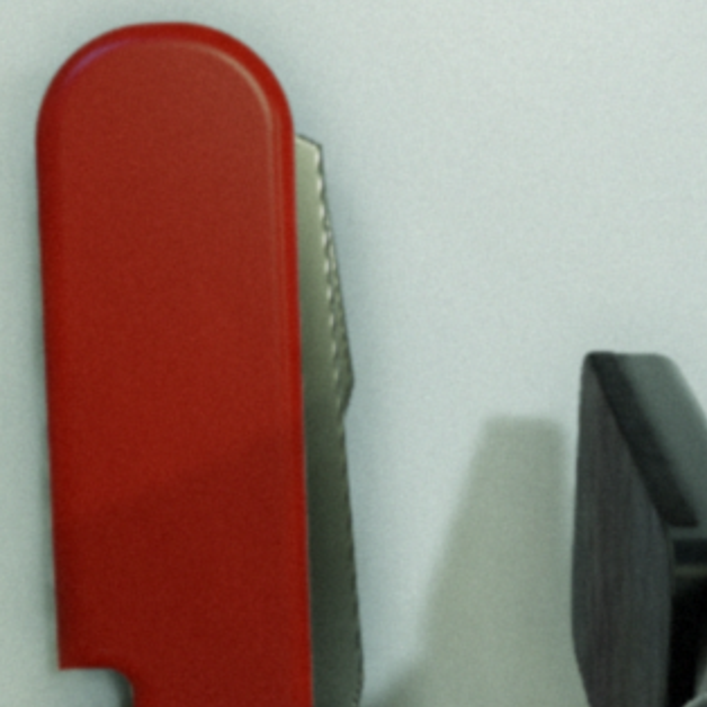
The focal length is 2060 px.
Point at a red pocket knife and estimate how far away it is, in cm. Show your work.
Location: (233, 496)
Endpoints: (47, 467), (346, 454)
Span in the image = √((346 − 47)² + (467 − 454)²) = 299 px
Real span ≈ 2.2 cm
Distance from the camera = focal length × real span ÷ span in the image = 2060 × 2.2 ÷ 299 = 15.2 cm
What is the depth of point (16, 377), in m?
0.165
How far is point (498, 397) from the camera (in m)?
0.166
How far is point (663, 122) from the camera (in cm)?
16.5
